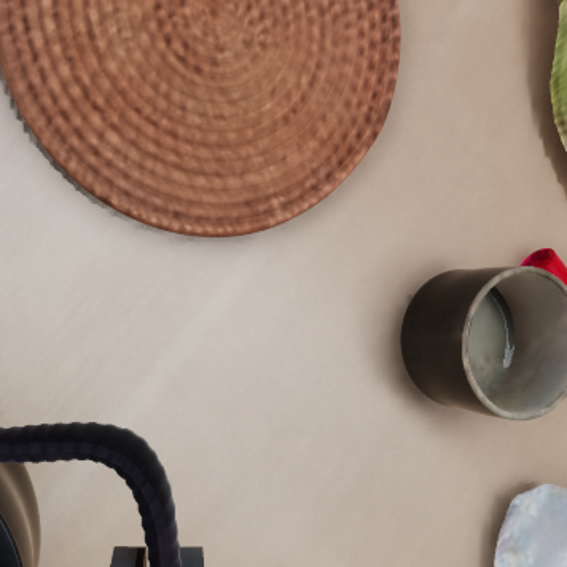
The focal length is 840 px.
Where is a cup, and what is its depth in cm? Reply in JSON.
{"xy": [529, 322], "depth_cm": 34.4}
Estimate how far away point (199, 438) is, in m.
0.31
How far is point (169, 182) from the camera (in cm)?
29.8
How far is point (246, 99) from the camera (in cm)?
30.7
